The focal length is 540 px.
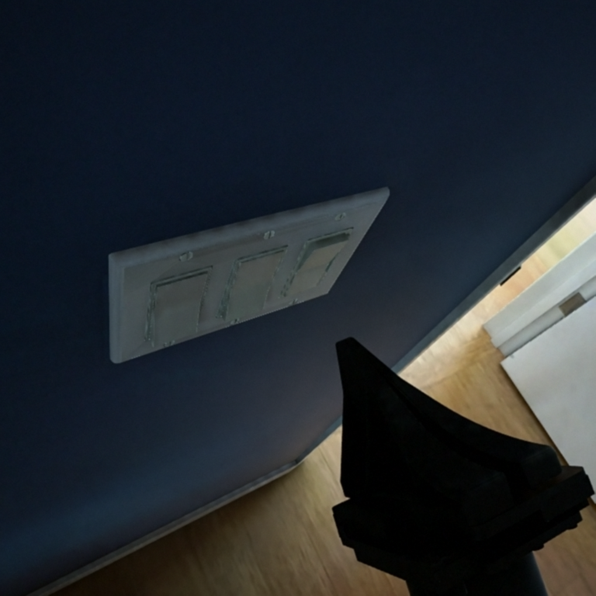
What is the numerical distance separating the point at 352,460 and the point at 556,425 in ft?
5.309

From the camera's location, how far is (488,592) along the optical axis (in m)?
0.211

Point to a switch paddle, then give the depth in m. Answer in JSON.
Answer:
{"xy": [182, 318], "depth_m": 0.307}

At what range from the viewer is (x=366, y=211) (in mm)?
312

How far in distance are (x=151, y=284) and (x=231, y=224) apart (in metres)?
0.049

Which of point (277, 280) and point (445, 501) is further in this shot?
point (277, 280)

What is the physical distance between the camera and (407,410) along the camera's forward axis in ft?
0.814

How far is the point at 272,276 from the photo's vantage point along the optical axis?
32.2 cm

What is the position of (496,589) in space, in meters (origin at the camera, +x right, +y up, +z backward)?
(0.078, -0.115, -0.211)

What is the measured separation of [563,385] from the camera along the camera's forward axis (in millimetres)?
1602

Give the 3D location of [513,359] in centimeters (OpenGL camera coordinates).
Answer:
(69.9, -20.0, -174.3)

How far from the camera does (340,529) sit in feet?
0.860

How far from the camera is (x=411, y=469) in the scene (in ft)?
0.743

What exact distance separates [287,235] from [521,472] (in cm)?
16.0

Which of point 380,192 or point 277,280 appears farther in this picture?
point 277,280

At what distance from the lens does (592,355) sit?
1.491 meters

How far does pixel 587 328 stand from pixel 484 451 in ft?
4.768

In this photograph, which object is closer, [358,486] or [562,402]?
[358,486]

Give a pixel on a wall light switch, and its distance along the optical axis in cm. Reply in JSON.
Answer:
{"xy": [141, 262], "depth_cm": 24.5}
